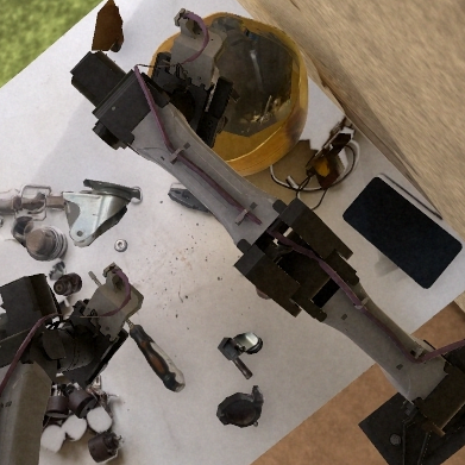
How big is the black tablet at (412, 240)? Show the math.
True size ≈ 15.5 cm
Endpoints: (358, 195), (445, 268)
Size in the image = sqrt((445 - 358)^2 + (268 - 195)^2) = 114 px
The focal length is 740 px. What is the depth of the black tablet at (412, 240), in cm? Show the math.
Distance = focal length * true size / size in the image = 740 * 15.5 / 114 = 100.6 cm
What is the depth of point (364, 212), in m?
1.078
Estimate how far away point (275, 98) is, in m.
1.109
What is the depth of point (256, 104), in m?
1.109
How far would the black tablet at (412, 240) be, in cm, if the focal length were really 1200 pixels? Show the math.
Distance = focal length * true size / size in the image = 1200 * 15.5 / 114 = 163.2 cm
